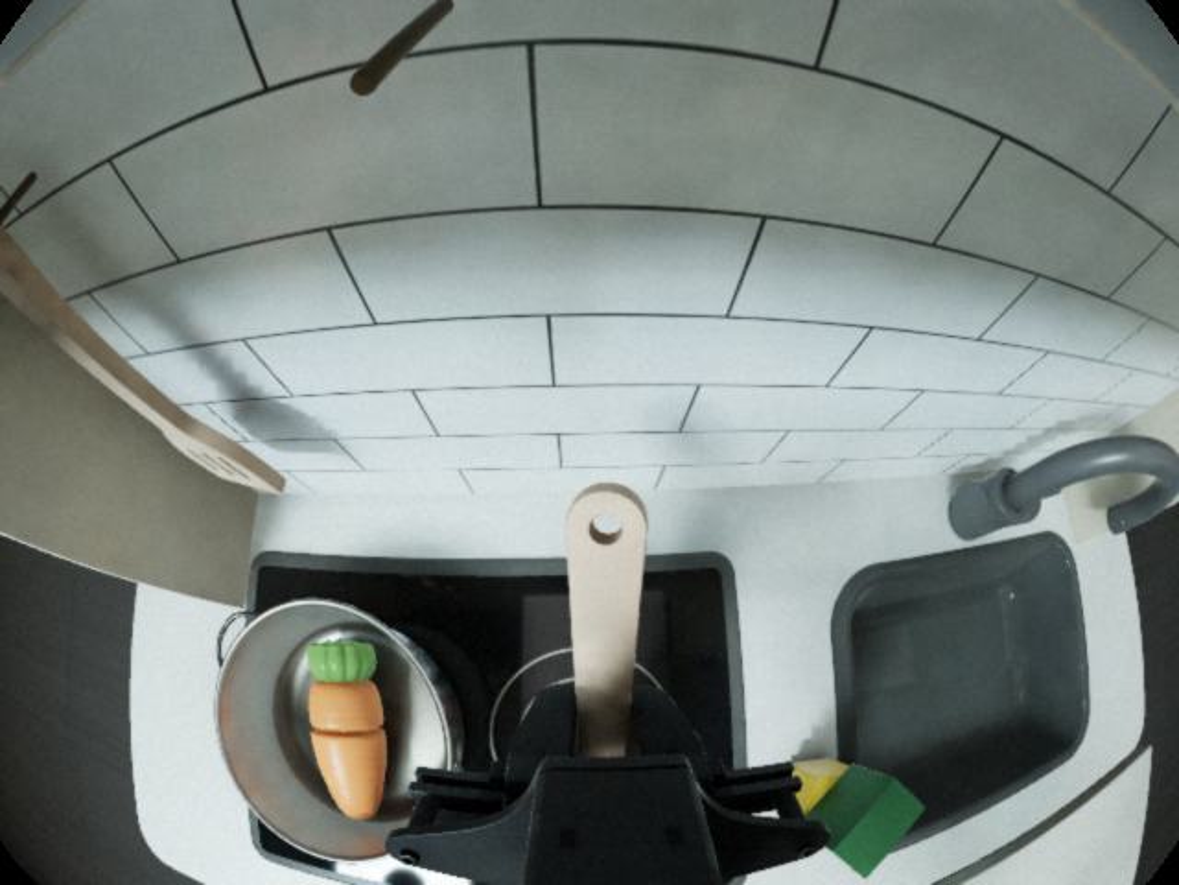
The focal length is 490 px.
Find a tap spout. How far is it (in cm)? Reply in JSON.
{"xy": [1085, 463], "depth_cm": 15.5}
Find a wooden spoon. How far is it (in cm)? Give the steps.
Location: (592, 566)
Opposite edges: (571, 620), (639, 620)
Span in the image = 639 - 571 = 68 px
Physical span ≈ 1.7 cm
Distance = focal length * physical span / span in the image = 490 * 1.7 / 68 = 12.2 cm
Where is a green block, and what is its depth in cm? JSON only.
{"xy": [870, 819], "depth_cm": 12.7}
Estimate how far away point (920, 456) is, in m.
0.234
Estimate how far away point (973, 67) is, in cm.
5.2
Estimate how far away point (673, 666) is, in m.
0.221
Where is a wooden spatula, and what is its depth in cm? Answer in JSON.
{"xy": [174, 419], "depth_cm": 11.6}
